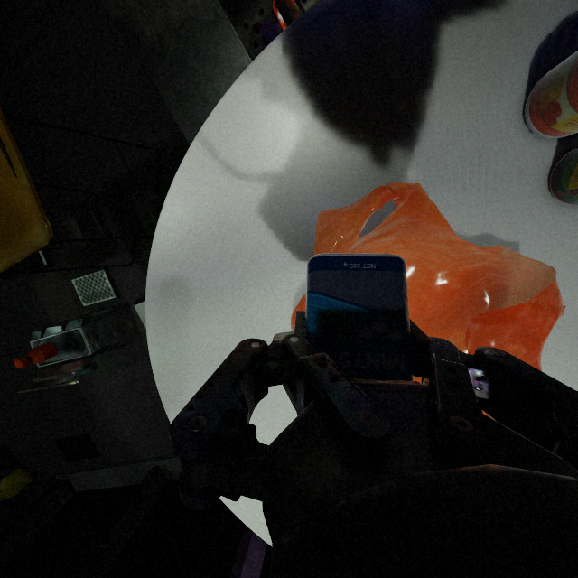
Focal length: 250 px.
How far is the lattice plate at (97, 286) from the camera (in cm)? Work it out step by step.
Physical span: about 21.1 cm
Edge pixels: (90, 272), (100, 303)
Span in pixels = sqrt((100 - 90)^2 + (303 - 272)^2) = 33 px
Distance from the camera = focal length * physical span / span in pixels = 250 * 21.1 / 33 = 159.8 cm
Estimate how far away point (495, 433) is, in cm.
7.2
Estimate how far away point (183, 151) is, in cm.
130.3
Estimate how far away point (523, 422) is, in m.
0.095
